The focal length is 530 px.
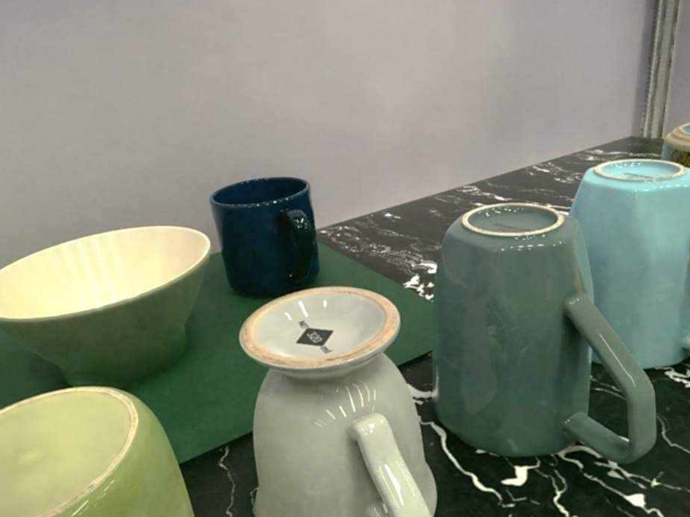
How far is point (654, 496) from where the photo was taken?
0.240 meters

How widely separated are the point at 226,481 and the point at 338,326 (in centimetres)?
11.2

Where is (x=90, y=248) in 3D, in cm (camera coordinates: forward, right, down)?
(42.9, -20.7, -0.8)

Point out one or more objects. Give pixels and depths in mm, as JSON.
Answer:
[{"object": "dark blue mug", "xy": [282, 235], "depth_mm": 441}, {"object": "white bowl", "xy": [65, 296], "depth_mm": 409}, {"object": "light grey mug", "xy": [339, 421], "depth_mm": 204}]

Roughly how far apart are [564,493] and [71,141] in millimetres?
486

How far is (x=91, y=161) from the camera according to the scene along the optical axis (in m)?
0.509

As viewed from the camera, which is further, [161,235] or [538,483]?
[161,235]

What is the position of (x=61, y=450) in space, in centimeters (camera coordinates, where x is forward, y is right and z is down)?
(17.5, -9.5, 6.4)

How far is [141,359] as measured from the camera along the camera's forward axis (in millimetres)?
356

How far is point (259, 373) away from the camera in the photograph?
357mm

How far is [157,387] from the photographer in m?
0.354

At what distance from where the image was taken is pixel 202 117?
0.554 m

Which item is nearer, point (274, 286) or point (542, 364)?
point (542, 364)

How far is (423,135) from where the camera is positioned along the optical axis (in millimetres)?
719

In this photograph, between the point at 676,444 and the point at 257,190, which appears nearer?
the point at 676,444

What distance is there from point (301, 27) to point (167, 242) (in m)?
0.302

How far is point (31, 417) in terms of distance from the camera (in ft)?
0.633

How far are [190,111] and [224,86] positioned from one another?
44mm
